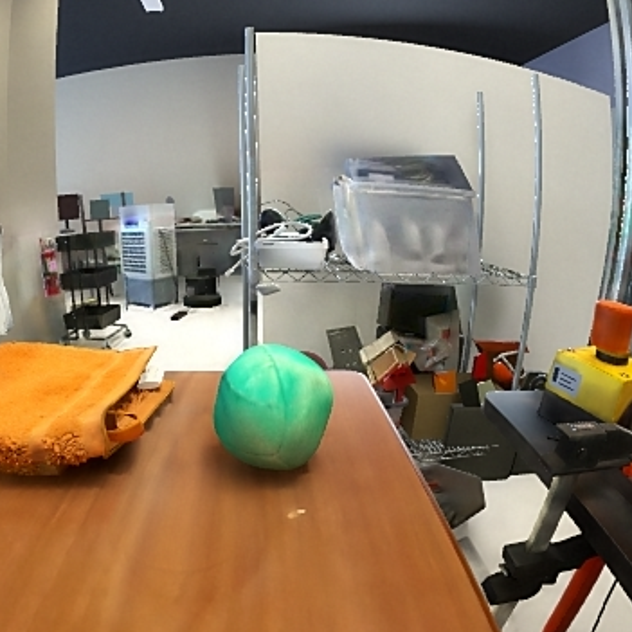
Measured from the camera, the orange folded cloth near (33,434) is 18.8cm away.
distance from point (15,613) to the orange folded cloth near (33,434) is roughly 9.8cm
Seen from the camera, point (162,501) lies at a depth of 19.7cm.
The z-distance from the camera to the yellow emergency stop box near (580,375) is 30.7cm.
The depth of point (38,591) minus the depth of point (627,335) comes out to -16.6cm.
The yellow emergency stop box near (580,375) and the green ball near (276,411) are 24.8cm apart.
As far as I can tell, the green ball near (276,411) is 20.7cm from the camera.
